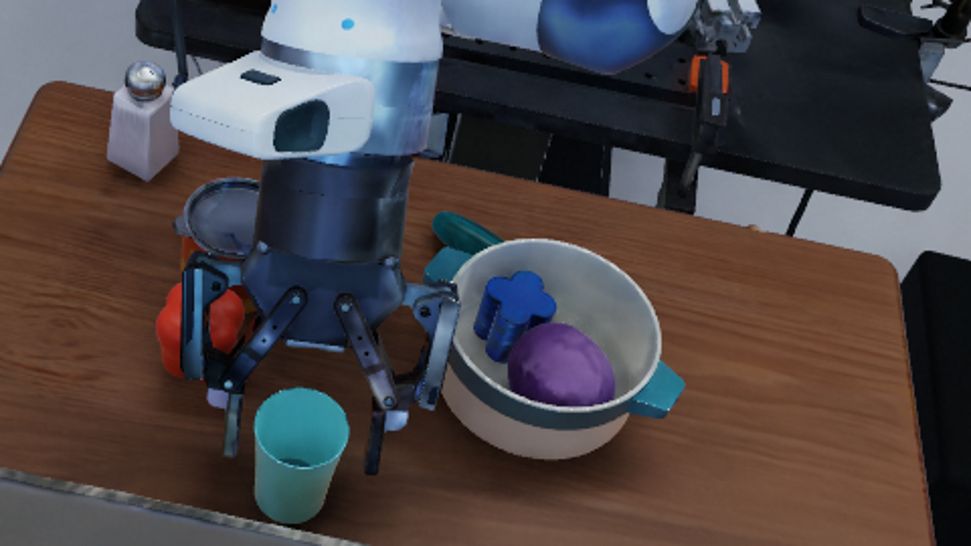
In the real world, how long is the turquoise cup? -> about 0.074 m
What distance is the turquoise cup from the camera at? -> about 0.753 m
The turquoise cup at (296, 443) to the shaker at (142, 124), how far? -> about 0.236 m
